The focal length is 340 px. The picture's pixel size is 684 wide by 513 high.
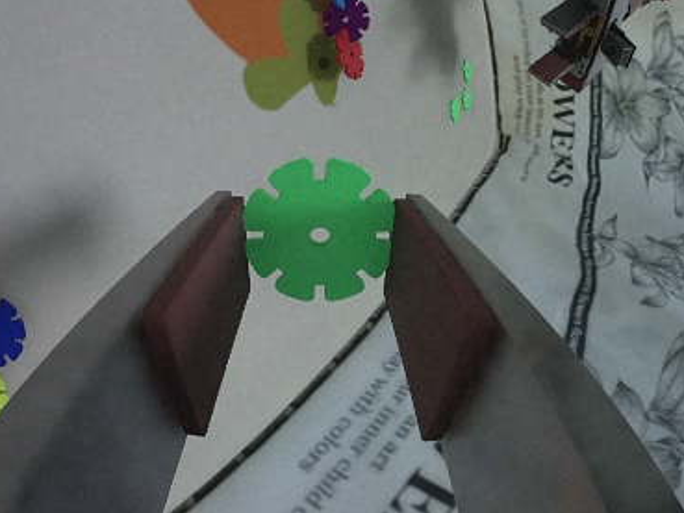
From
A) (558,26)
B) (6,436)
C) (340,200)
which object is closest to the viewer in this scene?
(6,436)

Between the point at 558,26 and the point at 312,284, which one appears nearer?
the point at 312,284

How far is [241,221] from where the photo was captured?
66 millimetres

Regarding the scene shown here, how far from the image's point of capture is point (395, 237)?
0.222 ft

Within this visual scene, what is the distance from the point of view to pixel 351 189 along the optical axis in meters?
0.066

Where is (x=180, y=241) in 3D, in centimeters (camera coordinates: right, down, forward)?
(-2.3, -0.2, 4.4)

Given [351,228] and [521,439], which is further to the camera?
[351,228]

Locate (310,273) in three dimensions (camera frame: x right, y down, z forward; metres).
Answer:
(-0.007, 0.004, 0.074)

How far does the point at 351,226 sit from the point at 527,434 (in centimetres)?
5.3

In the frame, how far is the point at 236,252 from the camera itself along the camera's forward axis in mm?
62

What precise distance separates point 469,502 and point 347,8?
22.7 cm

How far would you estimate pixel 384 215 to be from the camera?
69 millimetres

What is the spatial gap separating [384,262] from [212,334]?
0.133 ft

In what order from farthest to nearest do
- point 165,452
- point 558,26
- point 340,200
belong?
point 558,26 > point 340,200 > point 165,452

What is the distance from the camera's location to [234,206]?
0.200ft

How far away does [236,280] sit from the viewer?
2.47 inches

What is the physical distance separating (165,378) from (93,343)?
0.042 ft

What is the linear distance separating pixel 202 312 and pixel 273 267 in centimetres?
3.1

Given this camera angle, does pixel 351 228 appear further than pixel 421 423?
Yes

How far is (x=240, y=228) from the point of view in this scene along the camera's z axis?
65mm

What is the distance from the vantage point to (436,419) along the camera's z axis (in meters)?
0.041

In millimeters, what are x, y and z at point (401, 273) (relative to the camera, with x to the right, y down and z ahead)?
(11, 3, 63)

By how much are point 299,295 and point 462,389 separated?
0.153 ft
